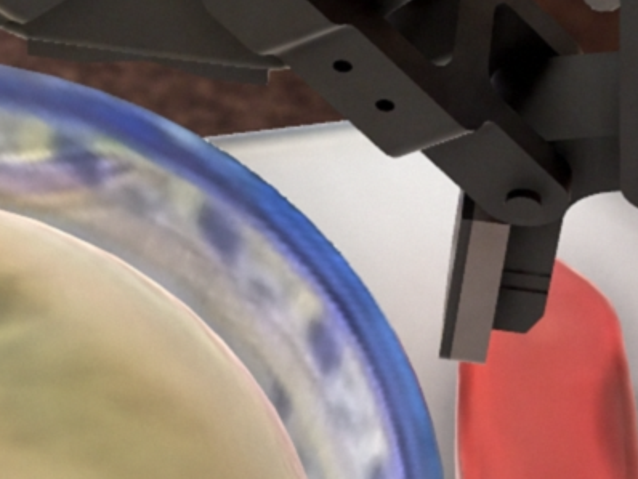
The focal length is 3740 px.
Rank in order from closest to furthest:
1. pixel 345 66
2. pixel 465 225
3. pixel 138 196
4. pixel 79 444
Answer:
pixel 345 66 → pixel 465 225 → pixel 79 444 → pixel 138 196

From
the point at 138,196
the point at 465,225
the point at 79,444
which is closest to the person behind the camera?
the point at 465,225

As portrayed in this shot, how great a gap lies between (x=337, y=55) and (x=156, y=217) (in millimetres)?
180

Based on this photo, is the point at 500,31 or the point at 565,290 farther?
the point at 565,290

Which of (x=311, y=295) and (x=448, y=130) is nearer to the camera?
(x=448, y=130)

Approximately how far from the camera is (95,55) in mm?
478

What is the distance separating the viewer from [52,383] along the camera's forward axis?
60.5 cm

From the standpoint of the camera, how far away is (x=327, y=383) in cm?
61.9

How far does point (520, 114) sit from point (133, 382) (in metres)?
0.138

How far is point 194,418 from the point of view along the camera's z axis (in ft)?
1.996

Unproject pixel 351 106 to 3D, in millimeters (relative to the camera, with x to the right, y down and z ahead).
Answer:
(4, -17, 469)

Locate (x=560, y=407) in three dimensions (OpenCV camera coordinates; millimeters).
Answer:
(41, 29, 643)

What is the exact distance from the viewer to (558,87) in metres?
0.491

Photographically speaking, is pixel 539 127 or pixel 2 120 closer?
pixel 539 127

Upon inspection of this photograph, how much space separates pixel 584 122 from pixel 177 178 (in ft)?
0.517

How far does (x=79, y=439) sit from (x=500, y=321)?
0.335ft

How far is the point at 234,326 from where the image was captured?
63.2cm

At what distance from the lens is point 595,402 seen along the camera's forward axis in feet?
2.114

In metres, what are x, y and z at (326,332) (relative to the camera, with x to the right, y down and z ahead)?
(0.001, 0.015, 0.619)

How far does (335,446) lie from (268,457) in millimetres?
13

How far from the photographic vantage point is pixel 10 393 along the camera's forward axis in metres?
0.601

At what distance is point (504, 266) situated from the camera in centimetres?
51.1

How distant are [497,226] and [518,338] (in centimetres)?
15.7
